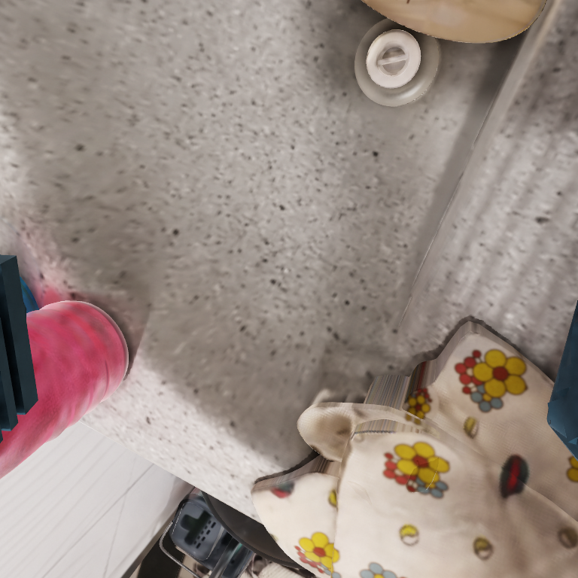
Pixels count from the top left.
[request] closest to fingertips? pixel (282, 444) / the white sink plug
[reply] pixel (282, 444)
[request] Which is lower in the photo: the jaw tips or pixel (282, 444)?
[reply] pixel (282, 444)
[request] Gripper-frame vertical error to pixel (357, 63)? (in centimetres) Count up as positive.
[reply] +6.3
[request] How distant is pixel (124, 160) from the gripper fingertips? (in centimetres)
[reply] 27.9
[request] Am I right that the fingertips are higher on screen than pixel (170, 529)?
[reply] yes
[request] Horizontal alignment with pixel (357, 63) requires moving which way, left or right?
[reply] right
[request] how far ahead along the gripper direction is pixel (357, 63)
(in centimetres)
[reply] 32.1
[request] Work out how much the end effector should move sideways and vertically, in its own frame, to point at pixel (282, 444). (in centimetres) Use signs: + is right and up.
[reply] -0.6, -13.7
